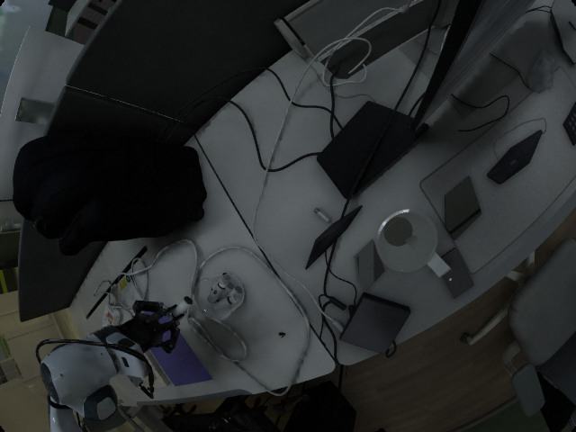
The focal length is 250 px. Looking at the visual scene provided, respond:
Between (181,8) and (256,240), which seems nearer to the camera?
(181,8)

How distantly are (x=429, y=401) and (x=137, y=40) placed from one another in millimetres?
2083

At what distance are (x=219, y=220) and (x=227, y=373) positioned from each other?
1.622 feet

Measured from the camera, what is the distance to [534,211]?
363 mm

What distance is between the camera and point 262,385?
610 millimetres

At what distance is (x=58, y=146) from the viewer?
0.290 m

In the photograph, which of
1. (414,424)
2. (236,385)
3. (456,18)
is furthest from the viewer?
(414,424)

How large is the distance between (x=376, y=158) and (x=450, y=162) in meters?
0.169

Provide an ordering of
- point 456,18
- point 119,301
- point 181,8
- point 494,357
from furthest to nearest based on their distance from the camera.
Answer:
point 494,357 > point 119,301 > point 181,8 > point 456,18

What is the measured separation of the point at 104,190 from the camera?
355 millimetres

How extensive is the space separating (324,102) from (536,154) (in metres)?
0.540

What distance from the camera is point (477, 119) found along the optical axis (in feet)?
1.317

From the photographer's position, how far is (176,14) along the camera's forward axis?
0.974ft

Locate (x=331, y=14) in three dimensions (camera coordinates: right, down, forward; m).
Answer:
(0.102, -0.470, 0.432)

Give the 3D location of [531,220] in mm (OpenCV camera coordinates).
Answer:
(562, 11, 367)

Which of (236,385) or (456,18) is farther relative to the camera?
(236,385)

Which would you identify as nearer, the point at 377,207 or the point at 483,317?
the point at 377,207

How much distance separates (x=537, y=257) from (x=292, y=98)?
152.8 cm

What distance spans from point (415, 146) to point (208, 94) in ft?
1.663

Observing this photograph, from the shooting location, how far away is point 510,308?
0.631m

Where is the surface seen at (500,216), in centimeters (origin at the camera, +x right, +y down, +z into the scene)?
(46.9, 0.1, 39.8)

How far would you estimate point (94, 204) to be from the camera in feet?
1.084

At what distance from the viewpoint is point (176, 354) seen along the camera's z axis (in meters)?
0.724
